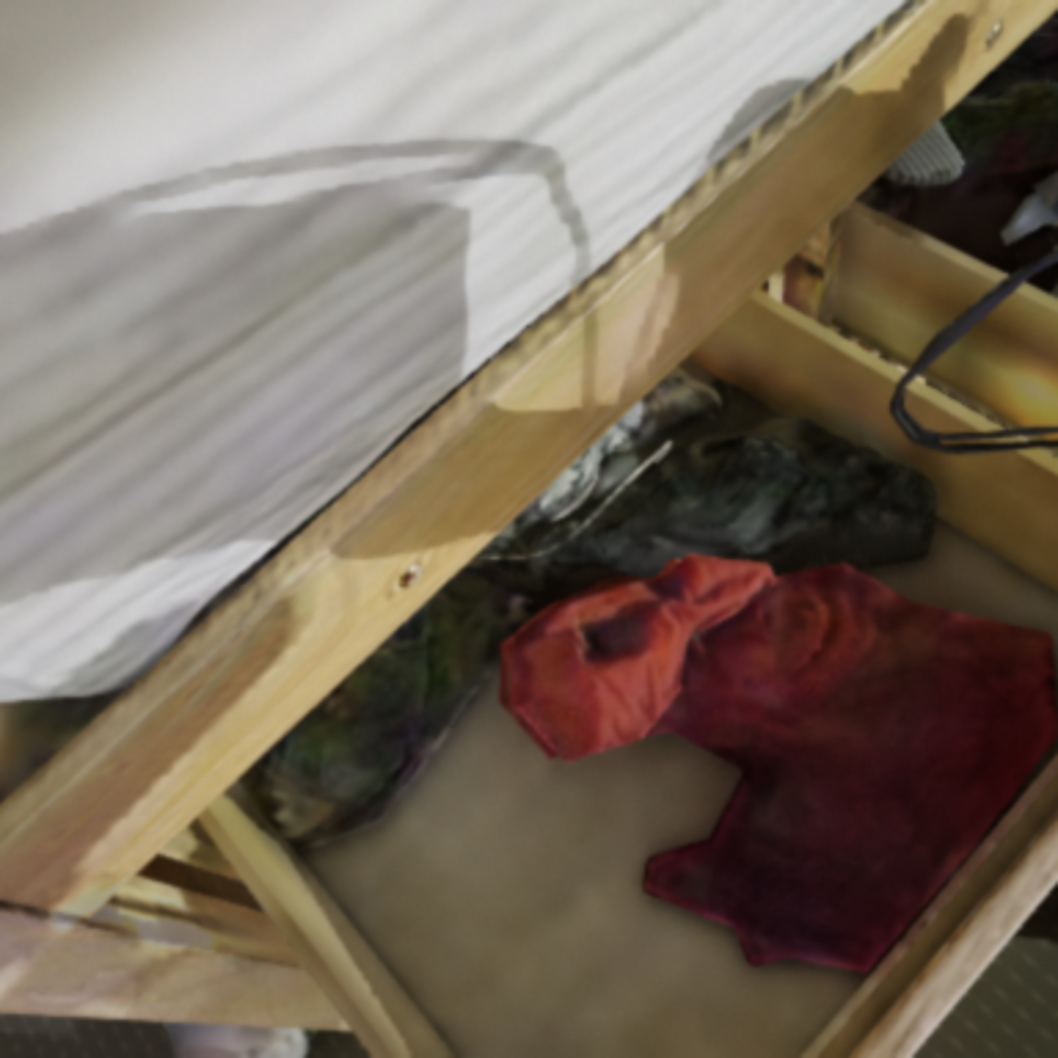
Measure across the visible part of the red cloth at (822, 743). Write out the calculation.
Actual size ≈ 31.6 cm
Endpoints: (603, 579), (969, 853)
Size in pixels = √((969 − 603)² + (853 − 579)²) = 457 px
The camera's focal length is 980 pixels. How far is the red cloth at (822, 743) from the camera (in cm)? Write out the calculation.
Depth = focal length × actual size ÷ size in pixels = 980 × 31.6 ÷ 457 = 67.8 cm
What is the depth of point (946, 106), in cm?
64.2
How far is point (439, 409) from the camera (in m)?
0.504
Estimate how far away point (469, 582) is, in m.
0.819
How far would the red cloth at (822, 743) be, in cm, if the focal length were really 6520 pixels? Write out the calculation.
Depth = focal length × actual size ÷ size in pixels = 6520 × 31.6 ÷ 457 = 450.8 cm
